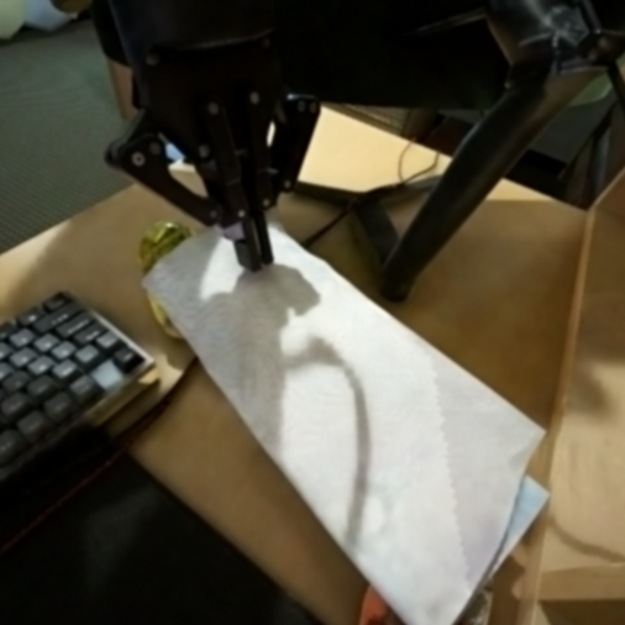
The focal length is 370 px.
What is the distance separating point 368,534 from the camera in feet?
0.663

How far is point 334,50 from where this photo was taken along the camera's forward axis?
1.363ft

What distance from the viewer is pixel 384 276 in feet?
1.381

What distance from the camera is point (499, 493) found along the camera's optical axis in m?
0.222

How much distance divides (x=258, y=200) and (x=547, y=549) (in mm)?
325

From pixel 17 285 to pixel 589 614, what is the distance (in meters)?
0.544

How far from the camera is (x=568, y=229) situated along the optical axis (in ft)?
1.916

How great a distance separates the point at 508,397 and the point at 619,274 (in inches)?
11.17

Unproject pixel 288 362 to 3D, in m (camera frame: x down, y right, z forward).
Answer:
(0.033, -0.016, 0.243)

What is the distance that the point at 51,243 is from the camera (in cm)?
42.4

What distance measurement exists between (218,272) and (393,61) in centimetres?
34.9

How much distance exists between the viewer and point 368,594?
0.752 feet

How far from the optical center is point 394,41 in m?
0.409

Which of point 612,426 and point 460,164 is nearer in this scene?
point 460,164

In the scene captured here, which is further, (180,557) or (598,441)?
(598,441)

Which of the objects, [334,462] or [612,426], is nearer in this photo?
[334,462]

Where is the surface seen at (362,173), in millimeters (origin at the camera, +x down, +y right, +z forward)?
(-230, 83, 608)
